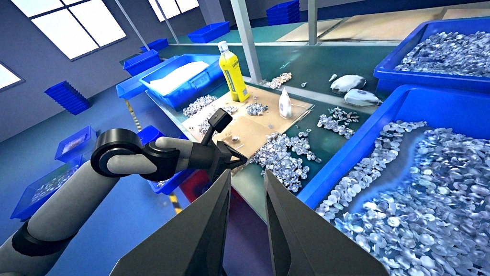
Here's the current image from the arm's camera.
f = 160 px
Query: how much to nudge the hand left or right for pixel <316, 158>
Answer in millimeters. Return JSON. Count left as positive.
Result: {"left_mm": -173}
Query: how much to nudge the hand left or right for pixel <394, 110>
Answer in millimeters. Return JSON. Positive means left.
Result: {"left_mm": -329}
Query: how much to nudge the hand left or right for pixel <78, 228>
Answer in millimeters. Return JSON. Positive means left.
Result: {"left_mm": 268}
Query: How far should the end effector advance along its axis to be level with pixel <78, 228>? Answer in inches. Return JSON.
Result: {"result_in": 2.3}
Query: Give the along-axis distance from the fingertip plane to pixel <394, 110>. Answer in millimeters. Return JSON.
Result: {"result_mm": 254}
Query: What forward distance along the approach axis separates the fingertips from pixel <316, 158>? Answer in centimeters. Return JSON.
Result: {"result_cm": 23.5}
